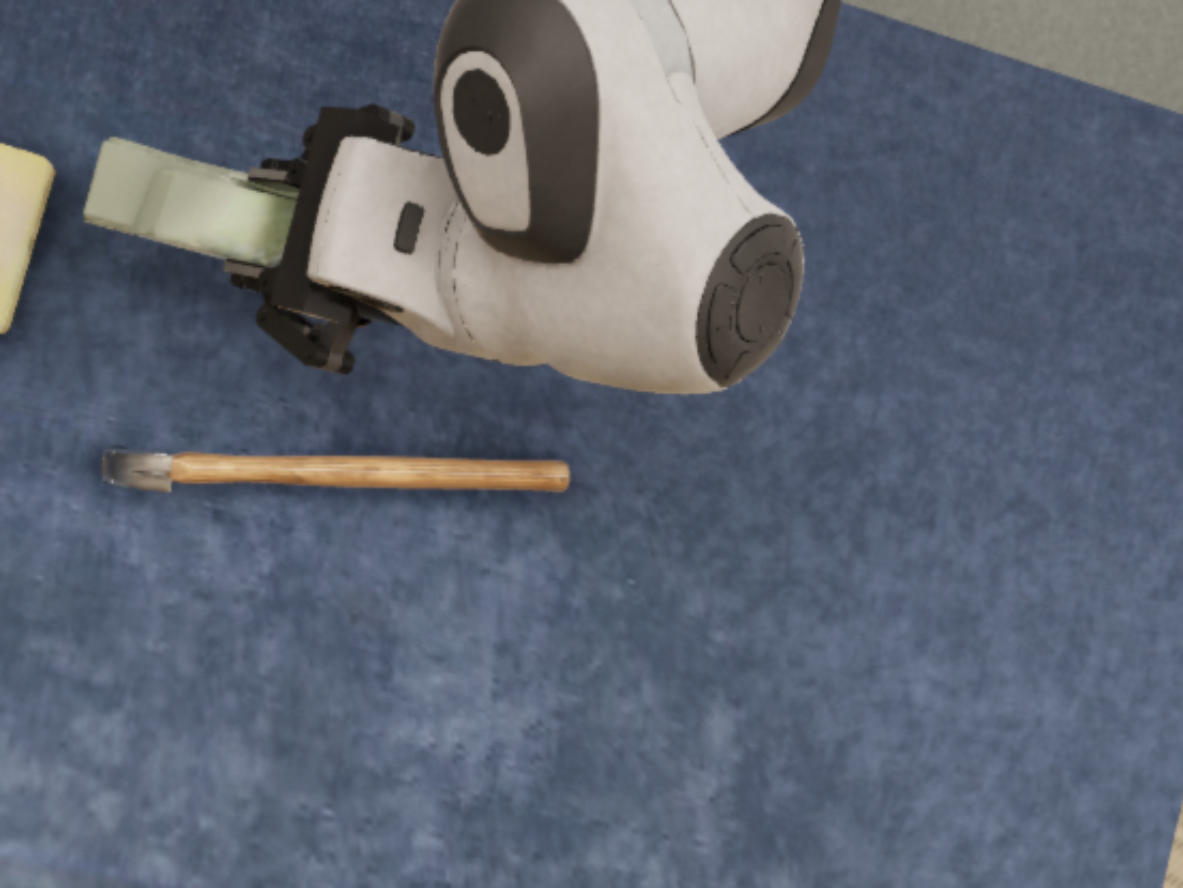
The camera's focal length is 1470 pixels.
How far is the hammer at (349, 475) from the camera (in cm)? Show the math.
True span ~ 29.2 cm
Opposite edges: (100, 467), (569, 483)
Span in pixels = sqrt((569 - 100)**2 + (483 - 467)**2) = 469 px
Distance = focal length * true span / span in pixels = 1470 * 29.2 / 469 = 91.5 cm
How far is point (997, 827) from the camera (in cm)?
106.5
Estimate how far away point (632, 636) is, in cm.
100.4
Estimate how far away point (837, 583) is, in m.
1.036
